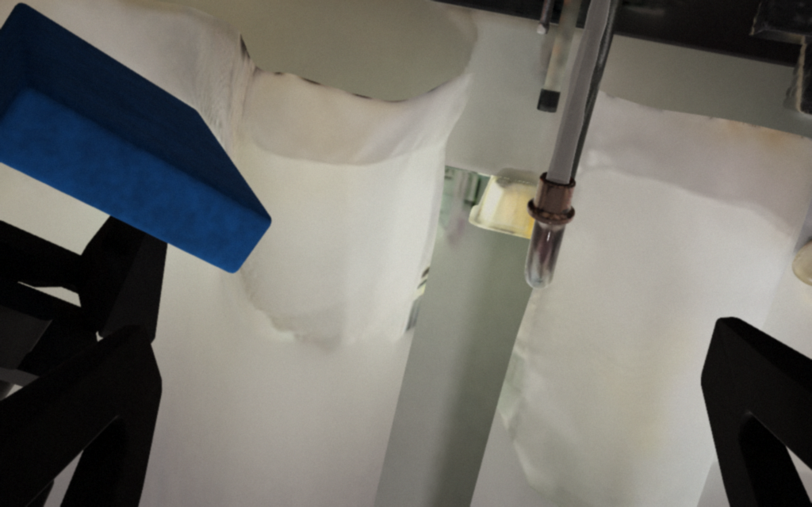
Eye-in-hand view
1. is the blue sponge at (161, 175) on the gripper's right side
No
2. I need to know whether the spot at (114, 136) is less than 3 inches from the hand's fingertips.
No
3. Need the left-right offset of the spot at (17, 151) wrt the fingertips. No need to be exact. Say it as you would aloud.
Left by four inches
